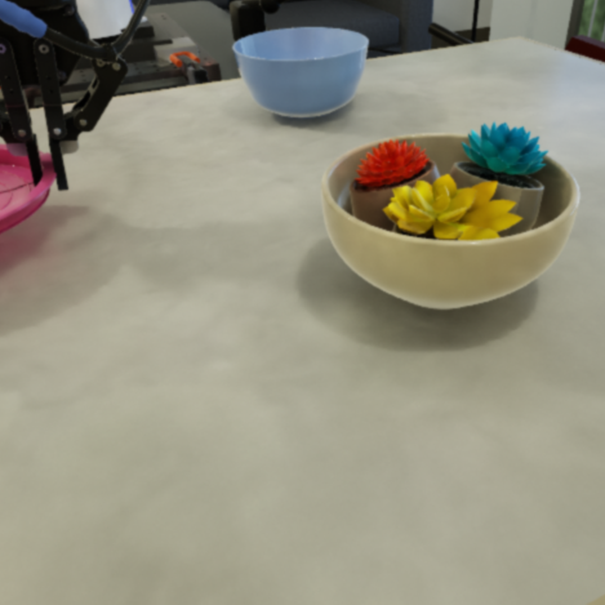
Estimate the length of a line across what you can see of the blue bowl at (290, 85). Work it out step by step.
Physical span ≈ 13.3 cm
Opposite edges: (239, 72), (363, 72)
Span in pixels = 363 - 239 = 124 px
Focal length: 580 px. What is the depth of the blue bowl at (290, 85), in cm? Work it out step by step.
Depth = focal length · physical span / span in pixels = 580 · 13.3 / 124 = 62.2 cm
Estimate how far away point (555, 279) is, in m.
0.386
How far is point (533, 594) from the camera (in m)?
0.219
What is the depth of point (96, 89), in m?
0.411
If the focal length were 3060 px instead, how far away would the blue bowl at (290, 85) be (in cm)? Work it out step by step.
Depth = focal length · physical span / span in pixels = 3060 · 13.3 / 124 = 328.2 cm
